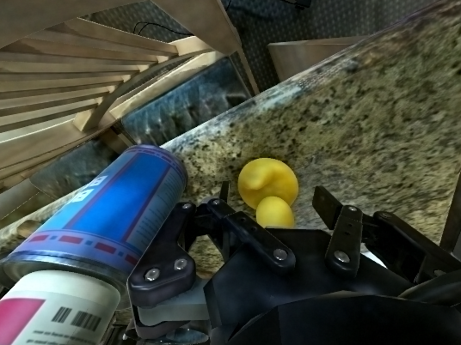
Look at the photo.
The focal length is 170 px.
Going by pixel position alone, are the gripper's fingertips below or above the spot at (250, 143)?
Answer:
In the image, the gripper's fingertips are below the spot at (250, 143).
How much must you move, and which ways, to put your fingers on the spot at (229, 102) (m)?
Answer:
About 0.065 metres left, 0.094 metres up and 0.343 metres forward.
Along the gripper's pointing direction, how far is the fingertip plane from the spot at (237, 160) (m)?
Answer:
Approximately 0.018 metres.
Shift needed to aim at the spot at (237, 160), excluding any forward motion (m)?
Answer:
0.033 metres left and 0.024 metres up to line up with the spot at (237, 160).
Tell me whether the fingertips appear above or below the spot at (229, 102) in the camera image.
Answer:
In the camera image, the fingertips are below the spot at (229, 102).
